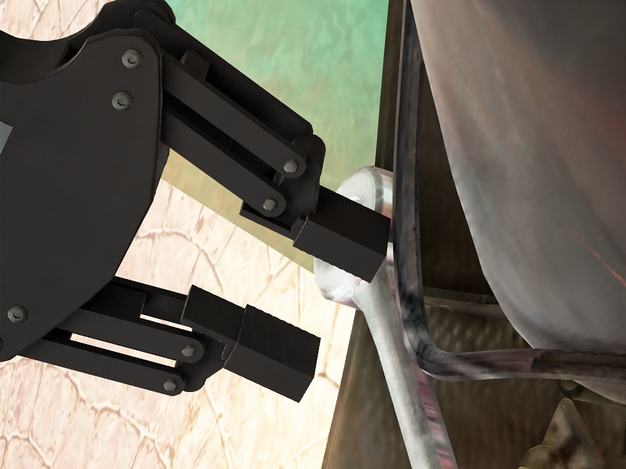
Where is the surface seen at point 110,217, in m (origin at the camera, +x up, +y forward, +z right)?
(0.004, 0.468, -0.044)

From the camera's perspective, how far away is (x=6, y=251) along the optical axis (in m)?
0.475

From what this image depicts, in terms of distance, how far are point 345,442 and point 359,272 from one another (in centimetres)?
6.7

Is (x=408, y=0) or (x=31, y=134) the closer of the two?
(x=31, y=134)

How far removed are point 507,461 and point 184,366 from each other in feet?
0.325

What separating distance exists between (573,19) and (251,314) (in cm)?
18.4

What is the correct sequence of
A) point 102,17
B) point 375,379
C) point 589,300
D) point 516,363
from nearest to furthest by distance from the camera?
1. point 589,300
2. point 516,363
3. point 102,17
4. point 375,379

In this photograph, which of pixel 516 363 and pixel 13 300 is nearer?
pixel 516 363

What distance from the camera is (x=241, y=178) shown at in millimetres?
464

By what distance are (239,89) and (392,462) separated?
112mm

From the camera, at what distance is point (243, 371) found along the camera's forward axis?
19.17 inches

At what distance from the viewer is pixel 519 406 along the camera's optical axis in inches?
21.59

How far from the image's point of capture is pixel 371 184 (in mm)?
516

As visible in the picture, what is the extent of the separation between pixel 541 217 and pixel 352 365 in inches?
5.26

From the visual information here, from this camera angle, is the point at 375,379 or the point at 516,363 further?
the point at 375,379

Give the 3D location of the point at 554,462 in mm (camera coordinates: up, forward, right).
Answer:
(-55, 514, 58)

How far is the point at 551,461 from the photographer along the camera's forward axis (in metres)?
0.515

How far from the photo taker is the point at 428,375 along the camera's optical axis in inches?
18.65

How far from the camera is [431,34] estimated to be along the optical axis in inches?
16.53

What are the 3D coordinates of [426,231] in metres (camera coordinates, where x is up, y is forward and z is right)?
(0.001, 0.544, 0.029)

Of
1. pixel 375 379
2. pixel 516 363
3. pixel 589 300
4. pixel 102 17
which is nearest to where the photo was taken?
pixel 589 300

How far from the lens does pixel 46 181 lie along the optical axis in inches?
18.33

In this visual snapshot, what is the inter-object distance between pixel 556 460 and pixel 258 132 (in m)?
0.118
